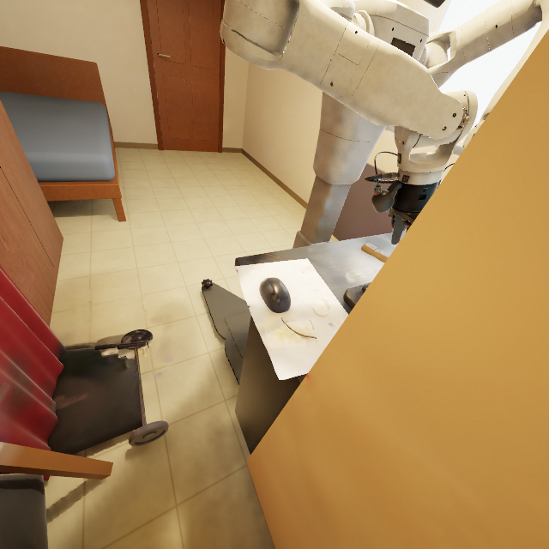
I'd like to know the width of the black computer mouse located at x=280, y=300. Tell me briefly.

Looks like 56 millimetres.

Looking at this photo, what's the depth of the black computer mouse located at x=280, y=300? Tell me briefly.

The black computer mouse located at x=280, y=300 sits about 501 millimetres away.

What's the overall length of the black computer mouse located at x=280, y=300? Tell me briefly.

Probably 86 millimetres.

